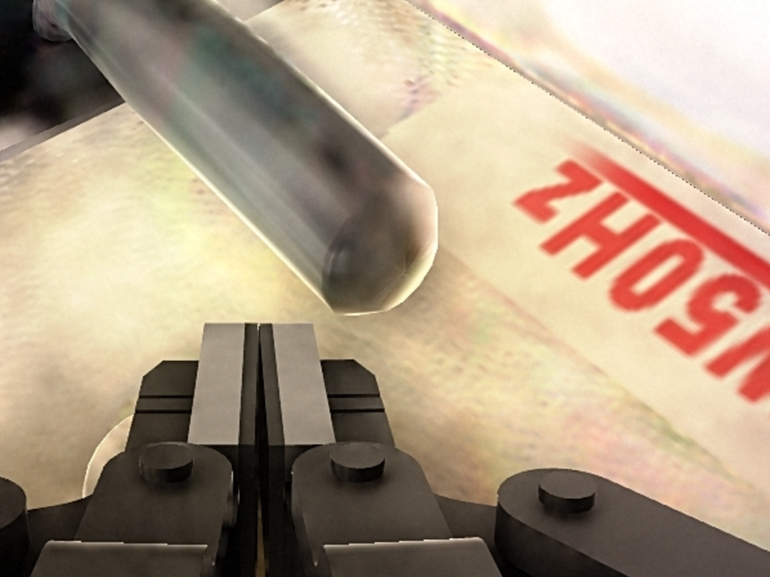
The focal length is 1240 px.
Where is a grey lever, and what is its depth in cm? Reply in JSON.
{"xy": [335, 165], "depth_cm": 15.9}
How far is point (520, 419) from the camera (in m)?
0.175
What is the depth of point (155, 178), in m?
0.207
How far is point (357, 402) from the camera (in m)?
0.140
